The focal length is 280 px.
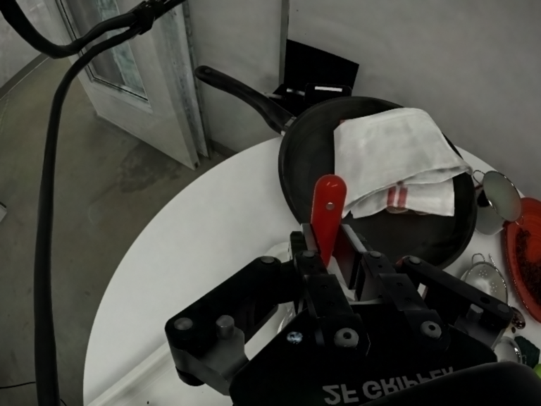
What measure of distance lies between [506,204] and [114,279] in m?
0.64

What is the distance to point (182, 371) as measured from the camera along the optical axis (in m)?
0.08

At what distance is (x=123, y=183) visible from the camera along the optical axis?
126.9 cm

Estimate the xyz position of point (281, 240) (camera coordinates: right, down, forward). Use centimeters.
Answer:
(1.5, 5.1, 37.1)

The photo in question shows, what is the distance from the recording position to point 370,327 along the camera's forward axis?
0.08m

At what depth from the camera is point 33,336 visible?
2.820 feet

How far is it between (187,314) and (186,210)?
32.6 cm

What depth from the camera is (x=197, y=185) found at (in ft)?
1.35

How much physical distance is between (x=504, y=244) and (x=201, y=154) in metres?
1.28

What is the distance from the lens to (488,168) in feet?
1.46

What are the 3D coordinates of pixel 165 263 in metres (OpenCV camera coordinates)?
(-0.142, 0.082, 0.351)

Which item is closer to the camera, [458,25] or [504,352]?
[504,352]

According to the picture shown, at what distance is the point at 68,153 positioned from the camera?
1374 mm

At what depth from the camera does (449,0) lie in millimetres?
341

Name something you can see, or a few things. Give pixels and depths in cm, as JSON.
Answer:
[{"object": "metal container", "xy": [499, 193], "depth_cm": 37.9}, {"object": "white cloth", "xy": [395, 150], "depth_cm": 34.9}]

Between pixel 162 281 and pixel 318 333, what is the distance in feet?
1.04

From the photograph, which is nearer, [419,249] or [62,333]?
[419,249]
